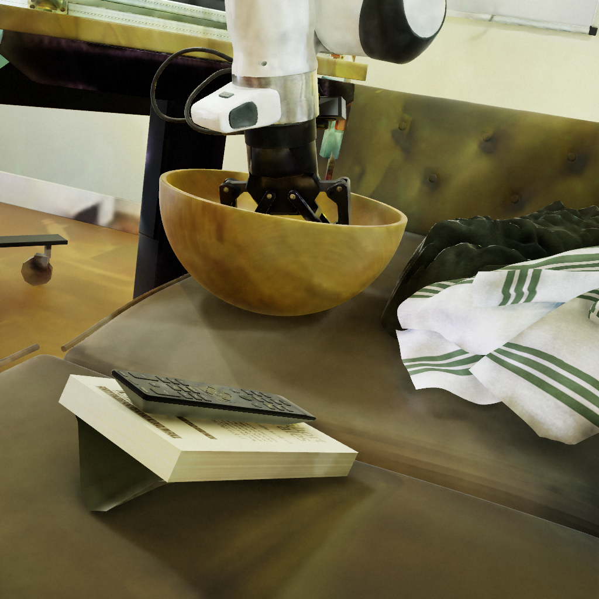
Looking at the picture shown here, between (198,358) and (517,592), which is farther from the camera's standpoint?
(198,358)

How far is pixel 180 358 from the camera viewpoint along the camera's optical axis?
28.39 inches

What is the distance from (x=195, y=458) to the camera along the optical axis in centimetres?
44.4

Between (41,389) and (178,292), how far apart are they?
0.275 m

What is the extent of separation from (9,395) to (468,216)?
96.1cm

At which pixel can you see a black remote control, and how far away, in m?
(273, 406), 0.566 m

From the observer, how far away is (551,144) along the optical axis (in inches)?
50.98

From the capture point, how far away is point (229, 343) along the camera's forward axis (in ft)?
2.484

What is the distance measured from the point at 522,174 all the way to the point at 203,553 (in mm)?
1042

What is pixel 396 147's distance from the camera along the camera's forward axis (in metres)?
1.375

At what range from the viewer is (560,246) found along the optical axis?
0.908 m

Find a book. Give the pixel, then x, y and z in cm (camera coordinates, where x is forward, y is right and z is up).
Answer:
[140, 454], at (45.1, -9.8, -9.6)

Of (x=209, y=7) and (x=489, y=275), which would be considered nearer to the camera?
(x=489, y=275)

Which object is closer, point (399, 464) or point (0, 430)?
point (0, 430)

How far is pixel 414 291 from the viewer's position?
0.841 meters

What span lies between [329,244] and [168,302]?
226 mm

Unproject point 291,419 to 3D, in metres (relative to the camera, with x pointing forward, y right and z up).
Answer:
(0.575, -0.006, -0.094)

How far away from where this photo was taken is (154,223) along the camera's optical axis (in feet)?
3.512

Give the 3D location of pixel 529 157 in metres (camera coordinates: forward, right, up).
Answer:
(1.306, 0.412, 0.254)
